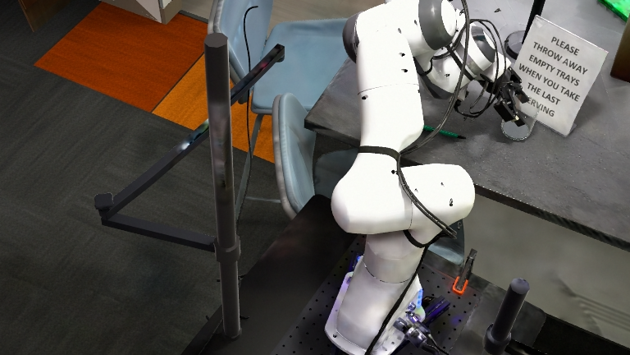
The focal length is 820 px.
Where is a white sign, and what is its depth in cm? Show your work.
Location: (568, 76)
Endpoints: (516, 61), (588, 92)
Size in the image = √((588 - 516)² + (92 - 61)²) = 78 px
Actual size ≈ 20.5 cm
Depth = focal length · actual size / size in the image = 820 · 20.5 / 78 = 215.5 cm
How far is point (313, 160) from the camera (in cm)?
332.9
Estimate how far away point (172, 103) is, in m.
3.512
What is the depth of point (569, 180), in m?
2.027
